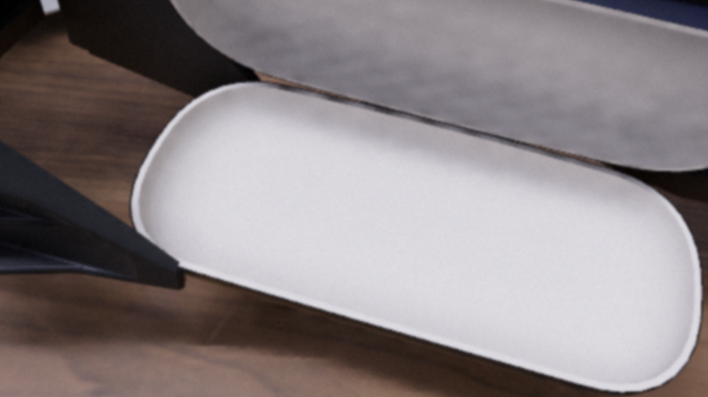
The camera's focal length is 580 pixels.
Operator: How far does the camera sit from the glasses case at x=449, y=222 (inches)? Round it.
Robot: Approx. 7 in
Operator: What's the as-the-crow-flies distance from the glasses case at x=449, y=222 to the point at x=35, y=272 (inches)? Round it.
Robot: Approx. 5 in
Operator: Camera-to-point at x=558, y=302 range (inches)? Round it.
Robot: Approx. 7 in
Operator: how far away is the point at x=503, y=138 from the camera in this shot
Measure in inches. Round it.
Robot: Approx. 7 in
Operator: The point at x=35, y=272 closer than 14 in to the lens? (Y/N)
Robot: Y
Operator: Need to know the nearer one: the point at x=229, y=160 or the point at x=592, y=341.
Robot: The point at x=592, y=341
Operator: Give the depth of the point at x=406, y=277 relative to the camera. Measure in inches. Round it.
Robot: Approx. 7 in
